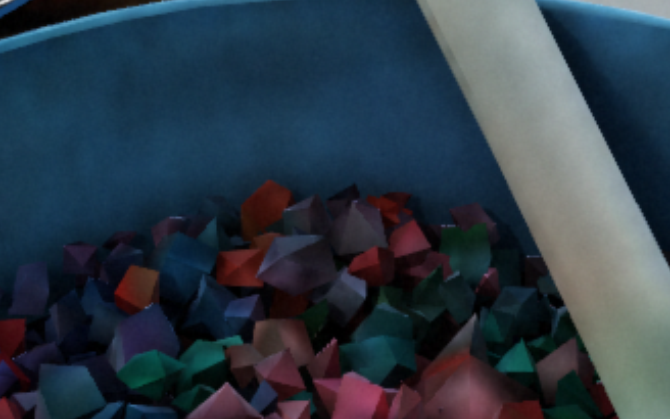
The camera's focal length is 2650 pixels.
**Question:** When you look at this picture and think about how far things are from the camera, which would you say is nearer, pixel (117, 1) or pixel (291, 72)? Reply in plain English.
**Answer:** That's pixel (291, 72).

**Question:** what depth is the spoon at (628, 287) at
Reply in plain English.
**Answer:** 268 mm.

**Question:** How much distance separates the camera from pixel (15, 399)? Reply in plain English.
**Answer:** 274 mm from the camera.

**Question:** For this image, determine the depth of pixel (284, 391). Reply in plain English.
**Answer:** Maybe 274 mm.

